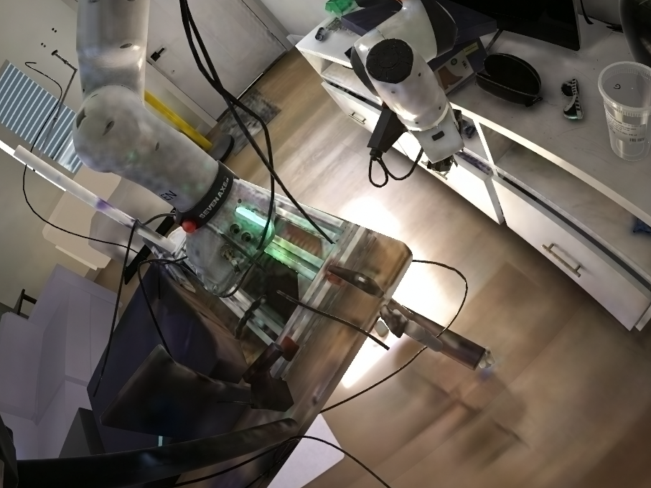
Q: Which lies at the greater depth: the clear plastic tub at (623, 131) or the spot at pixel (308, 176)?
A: spot at pixel (308, 176)
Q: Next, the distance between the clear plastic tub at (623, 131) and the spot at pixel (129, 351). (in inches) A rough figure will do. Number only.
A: 43
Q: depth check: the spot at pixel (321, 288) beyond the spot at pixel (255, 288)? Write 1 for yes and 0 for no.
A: 0
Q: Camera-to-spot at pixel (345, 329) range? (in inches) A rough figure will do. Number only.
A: 21
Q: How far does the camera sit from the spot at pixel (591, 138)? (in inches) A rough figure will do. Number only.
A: 21
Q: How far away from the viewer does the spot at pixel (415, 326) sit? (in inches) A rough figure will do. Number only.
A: 19
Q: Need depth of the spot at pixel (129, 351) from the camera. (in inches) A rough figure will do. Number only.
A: 29
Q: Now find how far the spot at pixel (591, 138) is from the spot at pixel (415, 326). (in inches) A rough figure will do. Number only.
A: 19
